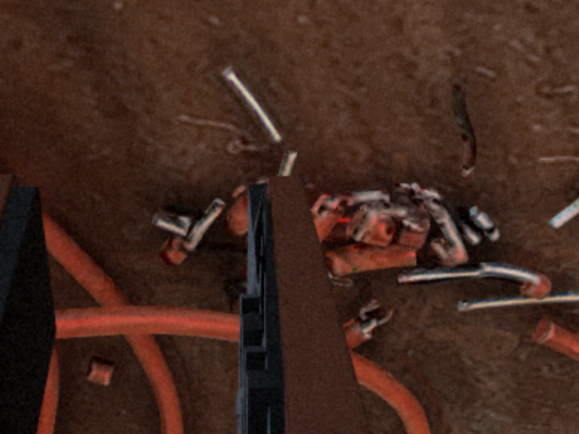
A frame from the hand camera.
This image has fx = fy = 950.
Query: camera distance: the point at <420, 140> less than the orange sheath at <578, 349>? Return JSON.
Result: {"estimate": true}
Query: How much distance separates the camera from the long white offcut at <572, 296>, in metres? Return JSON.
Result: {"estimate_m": 0.290}
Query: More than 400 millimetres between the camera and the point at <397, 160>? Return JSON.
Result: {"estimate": false}
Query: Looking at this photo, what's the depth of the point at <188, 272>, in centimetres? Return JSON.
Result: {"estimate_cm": 29.7}
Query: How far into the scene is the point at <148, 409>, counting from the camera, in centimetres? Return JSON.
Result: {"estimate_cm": 34.5}
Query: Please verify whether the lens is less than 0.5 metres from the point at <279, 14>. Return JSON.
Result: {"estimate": true}
